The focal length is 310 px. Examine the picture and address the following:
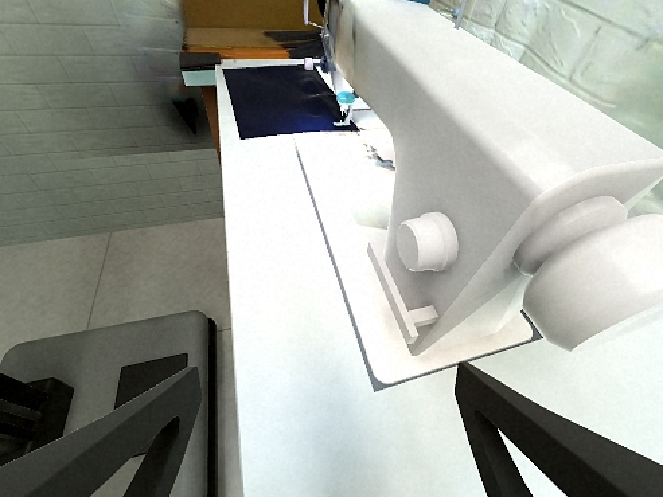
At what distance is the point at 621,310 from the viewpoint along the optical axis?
0.119 metres

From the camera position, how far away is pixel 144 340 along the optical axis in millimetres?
854

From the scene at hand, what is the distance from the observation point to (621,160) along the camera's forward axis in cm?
13.4

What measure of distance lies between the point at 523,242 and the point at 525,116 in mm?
68

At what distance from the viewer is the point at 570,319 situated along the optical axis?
0.133 m

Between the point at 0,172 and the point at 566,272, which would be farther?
the point at 0,172

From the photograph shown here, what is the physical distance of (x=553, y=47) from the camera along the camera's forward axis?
0.463m

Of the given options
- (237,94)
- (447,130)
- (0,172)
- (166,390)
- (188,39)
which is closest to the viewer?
(166,390)

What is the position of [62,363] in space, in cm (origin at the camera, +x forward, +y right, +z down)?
(81.0, -65.2, 27.3)

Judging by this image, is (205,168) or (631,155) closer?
(631,155)

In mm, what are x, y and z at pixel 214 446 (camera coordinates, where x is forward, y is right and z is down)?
(811, -282, 479)

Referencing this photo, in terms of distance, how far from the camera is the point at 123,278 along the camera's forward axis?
118.4cm

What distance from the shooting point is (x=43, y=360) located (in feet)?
2.663

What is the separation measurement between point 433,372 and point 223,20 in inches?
38.50

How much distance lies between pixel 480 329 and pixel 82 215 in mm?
1440

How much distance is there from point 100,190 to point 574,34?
141.0 cm

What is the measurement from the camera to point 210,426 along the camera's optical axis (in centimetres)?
82.6
